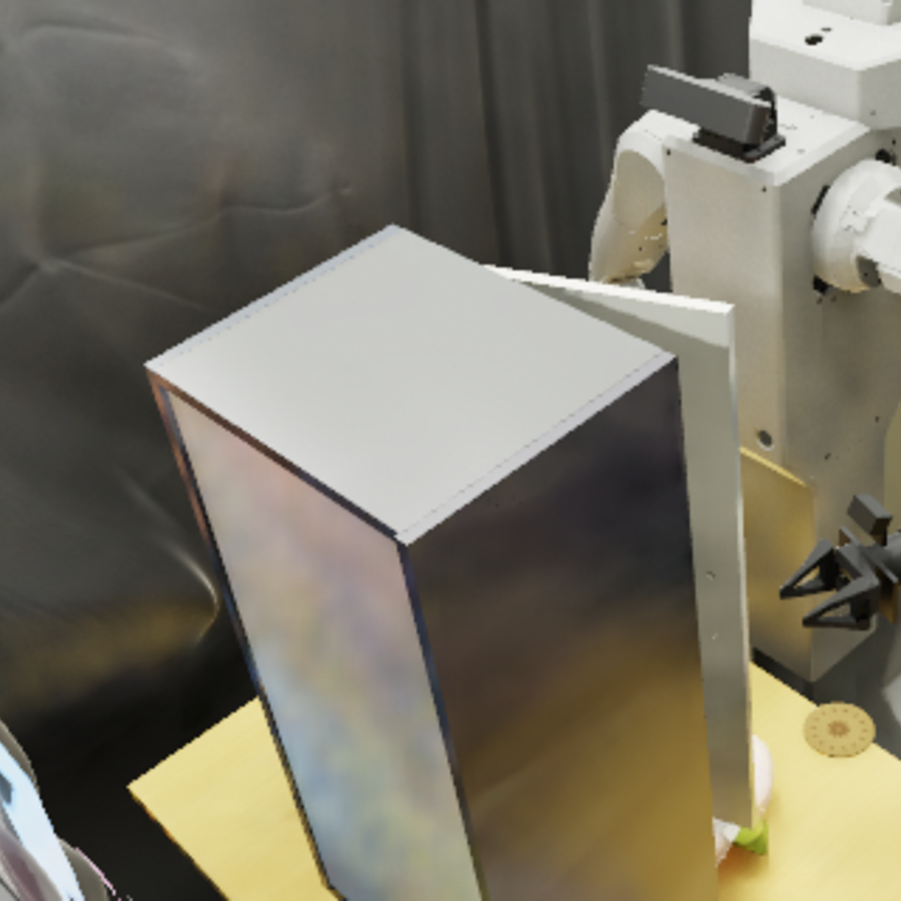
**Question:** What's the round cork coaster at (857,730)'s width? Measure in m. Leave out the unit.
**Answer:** 0.10

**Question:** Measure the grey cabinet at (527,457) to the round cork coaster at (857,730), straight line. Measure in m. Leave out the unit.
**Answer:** 1.08

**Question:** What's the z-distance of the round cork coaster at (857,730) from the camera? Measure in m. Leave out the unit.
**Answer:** 2.15

